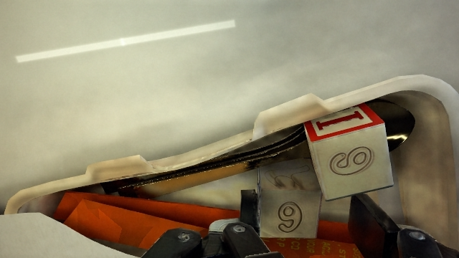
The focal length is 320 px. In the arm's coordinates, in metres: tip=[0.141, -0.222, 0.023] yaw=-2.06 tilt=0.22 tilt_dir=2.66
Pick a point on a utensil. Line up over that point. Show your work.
Utensil: pixel (214, 175)
Where the gripper would land: (291, 178)
Error right in the image ≈ -0.044 m
Error up in the image ≈ 0.007 m
Image right, in the arm's axes = (cos(yaw), sin(yaw)) = (cos(-2.06), sin(-2.06)) = (-0.470, -0.883)
Image up, in the arm's axes = (-sin(yaw), cos(yaw)) = (0.883, -0.470)
Move = error right * image right + error up * image up = -0.044 * (-0.470, -0.883) + 0.007 * (0.883, -0.470) = (0.027, 0.036) m
New position = tip + move = (0.141, -0.222) + (0.027, 0.036) = (0.168, -0.186) m
Distance to move = sqrt(0.027^2 + 0.036^2) = 0.045 m
Lined up already (within 0.02 m)? 0.045 >= 0.02, so no
